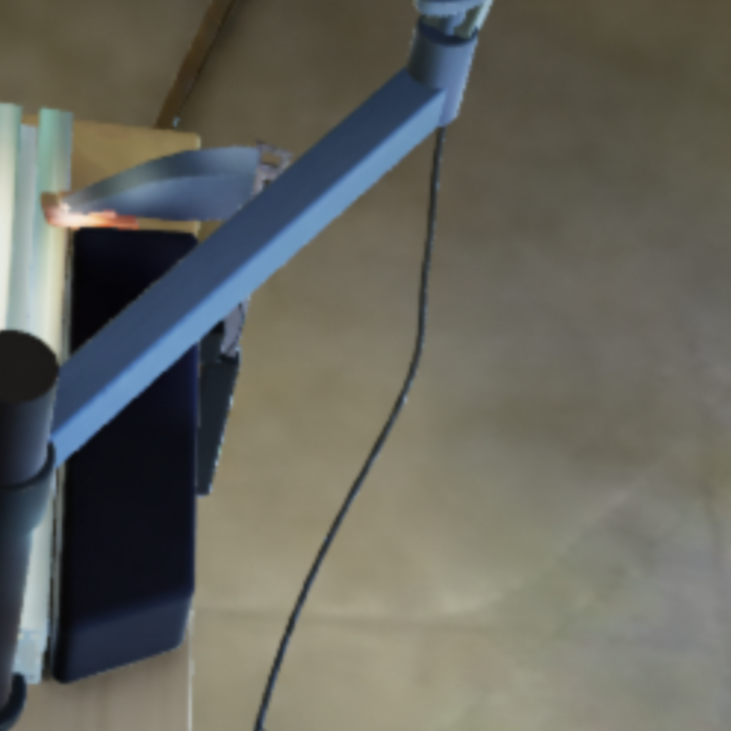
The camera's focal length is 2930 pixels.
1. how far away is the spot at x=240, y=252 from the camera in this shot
109.1 cm
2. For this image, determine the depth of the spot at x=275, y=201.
110.9 cm
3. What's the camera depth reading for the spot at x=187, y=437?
119.0 cm
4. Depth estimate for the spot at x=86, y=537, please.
115.3 cm
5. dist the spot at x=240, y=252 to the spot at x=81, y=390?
9.0 cm
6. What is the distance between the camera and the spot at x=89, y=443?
118.1 cm
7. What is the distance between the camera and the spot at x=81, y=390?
104.1 cm
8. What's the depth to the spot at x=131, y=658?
116.4 cm
